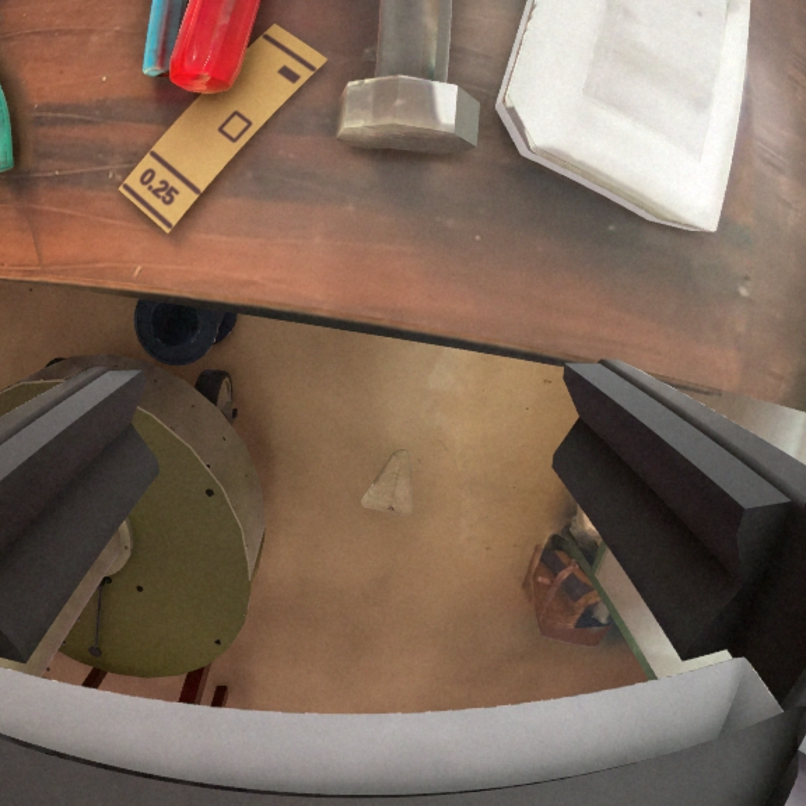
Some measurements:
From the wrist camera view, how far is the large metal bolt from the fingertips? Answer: around 105 mm
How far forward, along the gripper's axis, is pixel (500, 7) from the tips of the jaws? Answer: around 117 mm
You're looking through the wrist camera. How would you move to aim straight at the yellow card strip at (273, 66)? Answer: 35 mm left and 106 mm up
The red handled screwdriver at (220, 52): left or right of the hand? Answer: left
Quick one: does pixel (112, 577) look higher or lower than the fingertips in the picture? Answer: lower
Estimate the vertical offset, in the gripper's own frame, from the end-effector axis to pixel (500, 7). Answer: 140 mm up
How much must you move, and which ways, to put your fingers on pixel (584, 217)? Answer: 101 mm right, 45 mm up and 116 mm forward
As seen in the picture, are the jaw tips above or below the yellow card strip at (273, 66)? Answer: below
